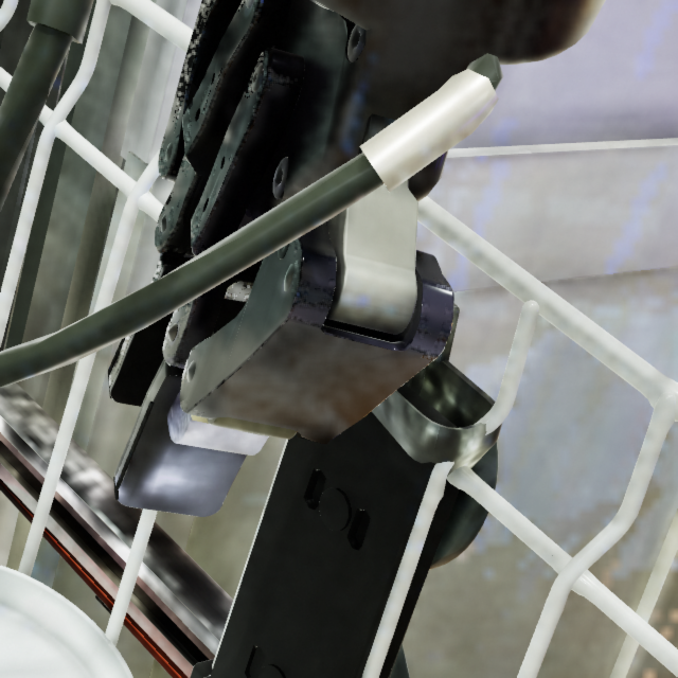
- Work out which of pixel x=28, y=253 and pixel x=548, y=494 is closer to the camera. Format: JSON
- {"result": "pixel x=28, y=253"}
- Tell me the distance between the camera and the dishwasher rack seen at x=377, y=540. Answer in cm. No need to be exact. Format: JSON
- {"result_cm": 47}
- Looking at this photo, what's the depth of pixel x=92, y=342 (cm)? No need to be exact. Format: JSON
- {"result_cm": 27}
